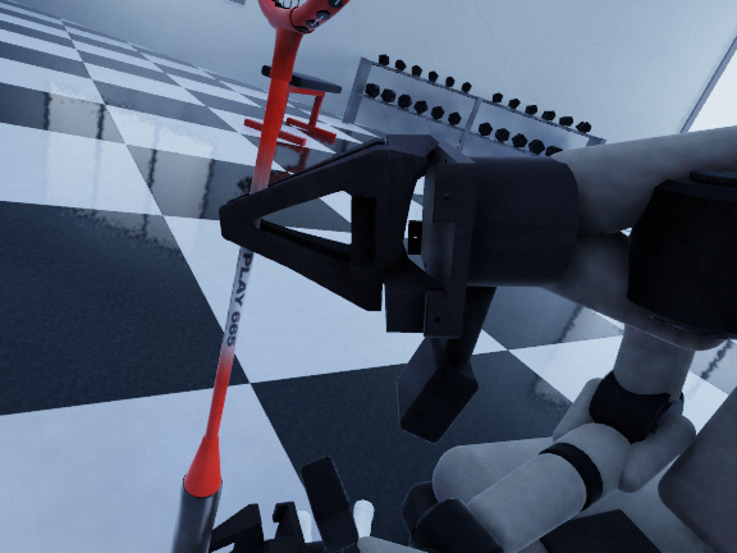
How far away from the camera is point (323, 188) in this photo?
179 mm

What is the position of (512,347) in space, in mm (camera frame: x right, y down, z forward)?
(426, 212, 1357)

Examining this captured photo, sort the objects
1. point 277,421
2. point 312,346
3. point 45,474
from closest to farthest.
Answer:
point 45,474 < point 277,421 < point 312,346

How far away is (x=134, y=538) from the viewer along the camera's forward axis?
52.7cm

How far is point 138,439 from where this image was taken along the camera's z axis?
0.648 metres

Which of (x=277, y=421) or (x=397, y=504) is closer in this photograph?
(x=397, y=504)

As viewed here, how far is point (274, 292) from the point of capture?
118.1 centimetres

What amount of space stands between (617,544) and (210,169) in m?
1.960

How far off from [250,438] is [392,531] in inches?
10.21

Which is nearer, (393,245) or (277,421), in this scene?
(393,245)

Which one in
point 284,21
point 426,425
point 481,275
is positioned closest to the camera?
point 284,21

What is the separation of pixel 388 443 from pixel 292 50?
756 millimetres

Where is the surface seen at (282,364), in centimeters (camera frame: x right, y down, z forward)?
(-17.9, 18.1, 92.0)

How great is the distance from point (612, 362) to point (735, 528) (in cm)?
114.6

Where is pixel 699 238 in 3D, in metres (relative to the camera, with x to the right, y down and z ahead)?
(0.110, -0.013, 0.154)

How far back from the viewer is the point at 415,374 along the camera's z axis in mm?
234

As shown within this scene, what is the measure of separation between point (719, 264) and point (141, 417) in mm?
743

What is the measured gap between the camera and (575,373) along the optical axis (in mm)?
1340

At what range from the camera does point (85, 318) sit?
84.4 centimetres

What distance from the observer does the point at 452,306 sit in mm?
162

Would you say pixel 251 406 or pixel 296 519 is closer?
pixel 296 519

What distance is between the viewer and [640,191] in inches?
6.67

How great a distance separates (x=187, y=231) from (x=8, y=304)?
0.582 meters
